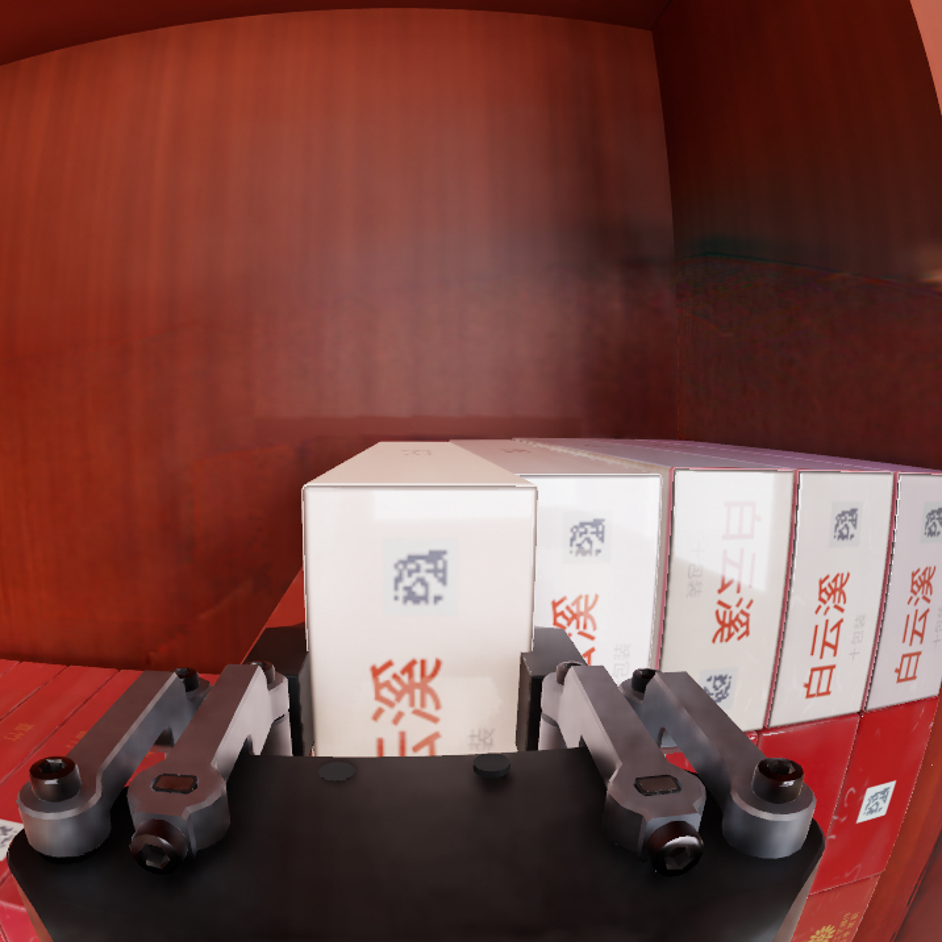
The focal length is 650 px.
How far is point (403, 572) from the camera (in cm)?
12.3
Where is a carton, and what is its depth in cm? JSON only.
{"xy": [830, 600], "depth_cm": 18.8}
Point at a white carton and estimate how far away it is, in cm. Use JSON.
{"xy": [445, 580], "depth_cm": 12.3}
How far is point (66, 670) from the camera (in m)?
0.465
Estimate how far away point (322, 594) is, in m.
0.123
